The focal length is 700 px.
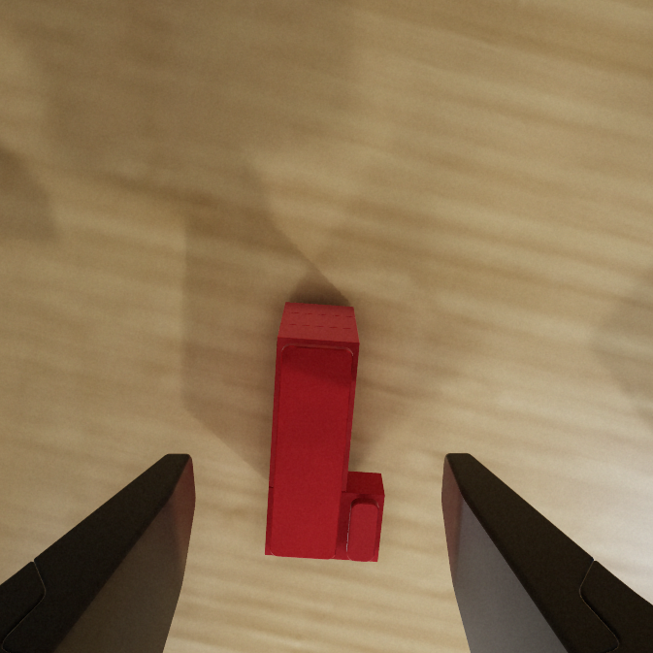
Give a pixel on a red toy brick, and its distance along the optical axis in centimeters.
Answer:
[327,493], 14.0 centimeters

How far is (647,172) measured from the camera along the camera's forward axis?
15.4 centimetres

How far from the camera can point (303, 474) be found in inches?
5.49

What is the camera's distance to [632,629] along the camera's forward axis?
0.072 m

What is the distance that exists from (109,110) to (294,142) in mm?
40

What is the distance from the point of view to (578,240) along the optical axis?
0.519ft

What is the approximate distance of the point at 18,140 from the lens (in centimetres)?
15.2

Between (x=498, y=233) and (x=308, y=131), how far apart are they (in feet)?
0.158

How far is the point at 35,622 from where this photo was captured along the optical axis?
74 millimetres

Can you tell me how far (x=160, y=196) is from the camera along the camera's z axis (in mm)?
155

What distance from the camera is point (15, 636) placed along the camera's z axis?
0.235 ft

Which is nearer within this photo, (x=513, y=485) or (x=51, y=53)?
(x=51, y=53)

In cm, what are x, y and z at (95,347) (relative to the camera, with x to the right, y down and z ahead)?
(-5.4, 0.5, 16.5)

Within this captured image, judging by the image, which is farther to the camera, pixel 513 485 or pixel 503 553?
pixel 513 485

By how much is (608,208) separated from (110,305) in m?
0.116

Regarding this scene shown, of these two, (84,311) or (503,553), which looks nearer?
(503,553)

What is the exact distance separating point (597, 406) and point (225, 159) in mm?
105

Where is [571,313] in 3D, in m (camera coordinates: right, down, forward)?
(0.057, -0.003, 0.163)
